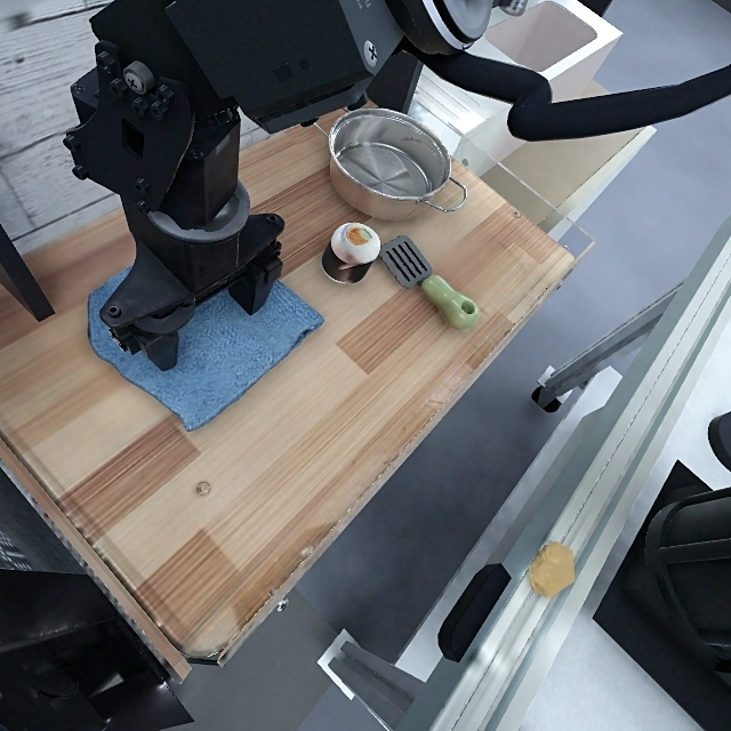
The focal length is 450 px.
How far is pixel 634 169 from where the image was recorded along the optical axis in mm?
1381

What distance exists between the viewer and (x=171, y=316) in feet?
0.699

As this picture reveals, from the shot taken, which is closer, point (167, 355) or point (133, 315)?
point (133, 315)

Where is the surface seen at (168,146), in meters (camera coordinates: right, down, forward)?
(-0.057, -0.063, 0.131)

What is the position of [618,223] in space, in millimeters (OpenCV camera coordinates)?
(696, -391, 1250)

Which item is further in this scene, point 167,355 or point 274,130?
point 167,355

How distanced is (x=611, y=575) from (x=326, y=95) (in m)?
0.363

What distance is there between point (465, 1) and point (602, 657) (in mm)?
365

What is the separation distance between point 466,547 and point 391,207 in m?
0.629

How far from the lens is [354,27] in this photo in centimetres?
7.4

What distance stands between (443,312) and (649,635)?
23.4cm

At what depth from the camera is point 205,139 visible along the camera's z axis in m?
0.147

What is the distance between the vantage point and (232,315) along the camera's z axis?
28.3cm

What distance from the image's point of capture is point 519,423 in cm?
90.2

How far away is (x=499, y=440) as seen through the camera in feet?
2.872

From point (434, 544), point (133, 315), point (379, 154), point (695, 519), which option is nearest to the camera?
point (133, 315)

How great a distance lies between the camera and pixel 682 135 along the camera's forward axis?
5.036 feet
